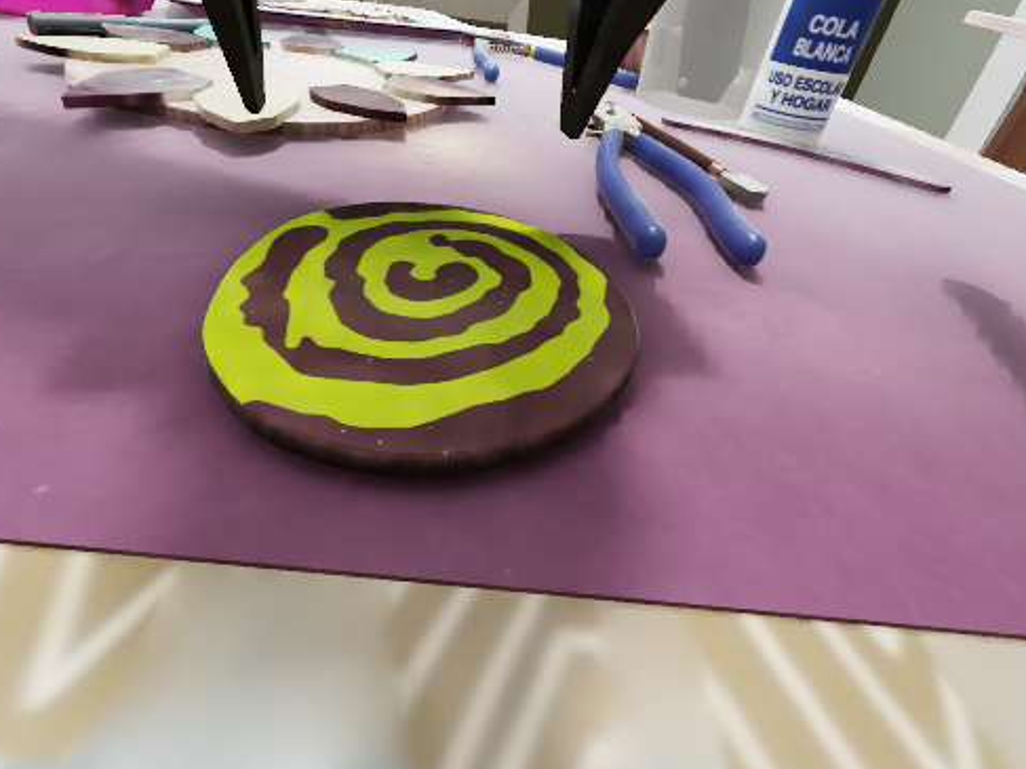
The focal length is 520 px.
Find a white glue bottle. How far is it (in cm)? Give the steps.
Location: (793, 91)
Endpoints: (773, 37), (852, 69)
Size in pixels = √((852 − 773)² + (69 − 37)²) = 85 px
Physical size ≈ 5.4 cm
Distance = focal length × physical size ÷ size in pixels = 520 × 5.4 ÷ 85 = 33.0 cm
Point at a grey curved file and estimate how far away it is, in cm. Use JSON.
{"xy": [915, 182], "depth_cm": 31.8}
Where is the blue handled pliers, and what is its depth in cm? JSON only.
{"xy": [637, 222], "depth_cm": 18.5}
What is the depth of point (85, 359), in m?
0.113
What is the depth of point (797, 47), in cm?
33.9
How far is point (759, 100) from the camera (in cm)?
36.6
